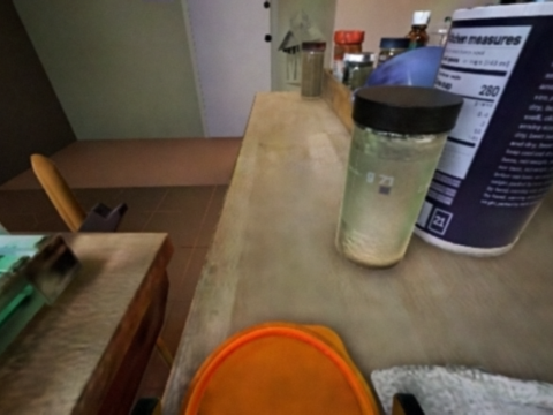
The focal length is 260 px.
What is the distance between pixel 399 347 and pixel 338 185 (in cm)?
16.3

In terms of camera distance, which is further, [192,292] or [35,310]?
[192,292]

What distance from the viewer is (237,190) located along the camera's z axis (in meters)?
0.257

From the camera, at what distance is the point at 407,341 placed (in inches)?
5.20

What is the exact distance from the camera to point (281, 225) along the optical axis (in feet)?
0.694

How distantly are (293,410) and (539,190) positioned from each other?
0.590 feet

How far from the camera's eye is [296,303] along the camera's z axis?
15.2cm

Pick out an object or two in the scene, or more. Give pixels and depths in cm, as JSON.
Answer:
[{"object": "small spice jar", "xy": [398, 190], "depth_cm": 13.3}]

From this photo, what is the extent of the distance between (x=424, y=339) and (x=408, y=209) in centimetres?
6.8

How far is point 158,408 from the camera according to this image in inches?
3.59

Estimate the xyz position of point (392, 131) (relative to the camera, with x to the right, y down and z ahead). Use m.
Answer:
(0.053, -0.034, 0.117)

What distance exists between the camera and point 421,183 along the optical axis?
0.132 m

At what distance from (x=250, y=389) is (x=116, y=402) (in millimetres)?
166

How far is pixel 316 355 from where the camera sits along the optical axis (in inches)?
4.74

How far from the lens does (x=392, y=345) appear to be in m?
0.131

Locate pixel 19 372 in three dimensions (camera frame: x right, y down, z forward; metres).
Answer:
(-0.168, 0.108, 0.171)

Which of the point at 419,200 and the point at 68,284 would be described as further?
the point at 68,284

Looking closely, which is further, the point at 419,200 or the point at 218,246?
the point at 218,246
